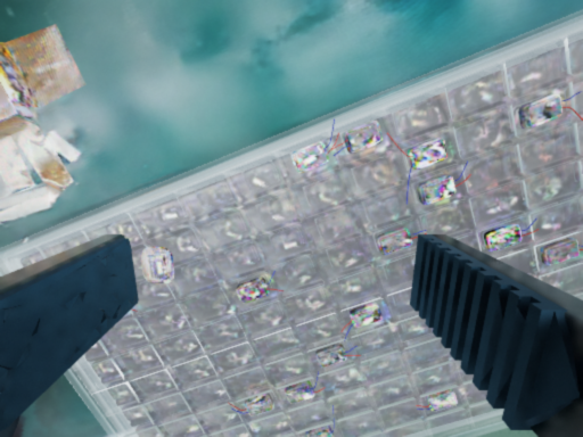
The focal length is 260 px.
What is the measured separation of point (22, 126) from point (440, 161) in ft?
0.942

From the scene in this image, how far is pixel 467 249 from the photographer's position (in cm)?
6.6

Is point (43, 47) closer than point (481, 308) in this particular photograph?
No

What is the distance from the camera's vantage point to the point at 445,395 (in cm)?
21.2

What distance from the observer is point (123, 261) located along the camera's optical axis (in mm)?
76

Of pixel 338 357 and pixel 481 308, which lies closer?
pixel 481 308

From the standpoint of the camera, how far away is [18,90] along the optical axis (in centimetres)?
17.3

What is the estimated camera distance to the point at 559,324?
3.9cm

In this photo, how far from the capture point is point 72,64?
17.4 cm

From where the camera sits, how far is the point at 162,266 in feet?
0.594

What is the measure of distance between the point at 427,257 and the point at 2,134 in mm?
275

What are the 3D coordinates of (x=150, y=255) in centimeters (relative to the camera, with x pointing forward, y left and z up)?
(18.0, 9.9, -2.6)

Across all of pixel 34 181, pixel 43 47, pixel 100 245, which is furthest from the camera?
pixel 34 181

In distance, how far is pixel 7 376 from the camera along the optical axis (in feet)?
0.146

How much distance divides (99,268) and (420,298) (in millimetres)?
90

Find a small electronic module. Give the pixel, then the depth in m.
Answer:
(162, 257), 0.179 m

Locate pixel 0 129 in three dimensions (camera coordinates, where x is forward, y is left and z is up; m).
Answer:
(0.177, 0.200, 0.062)

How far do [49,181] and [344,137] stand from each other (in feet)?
0.716

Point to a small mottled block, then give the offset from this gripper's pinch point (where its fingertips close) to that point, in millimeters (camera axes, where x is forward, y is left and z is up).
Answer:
[262,406], offset (131, 19, -139)
